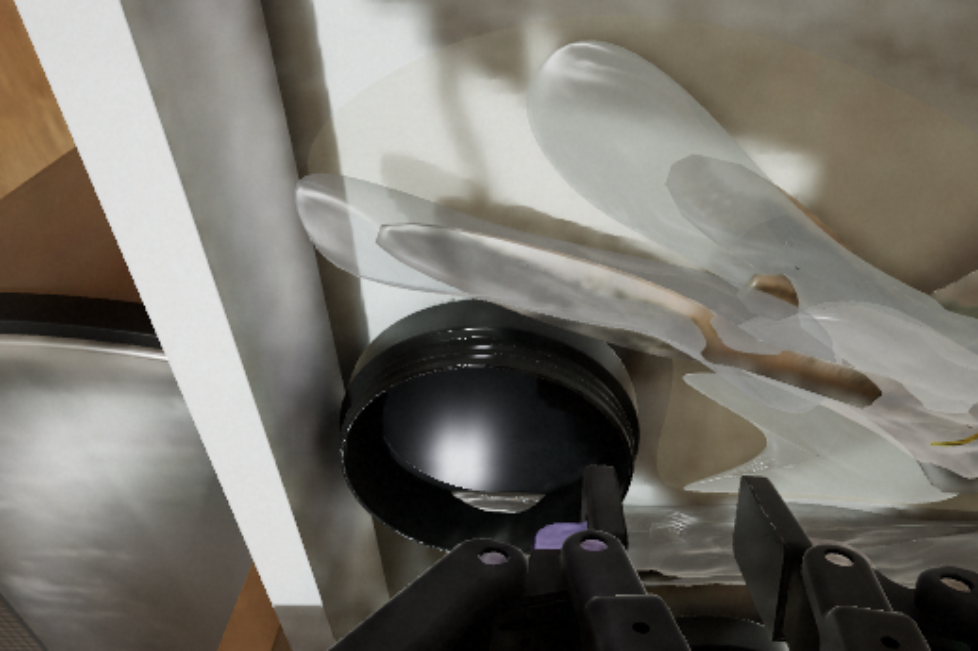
gripper move to the plastic wrapped utensils @ column 712, row 174 (L/R, U/D, F/B): Right: 0.9 cm, then up: 8.3 cm, then forward: 1.4 cm
gripper-frame up/down to the surface at column 12, row 234: Up: 5.6 cm
the surface at column 472, row 333 approach-axis distance ahead of gripper: 2.3 cm
range to the surface at column 912, row 83 from gripper tips: 11.8 cm
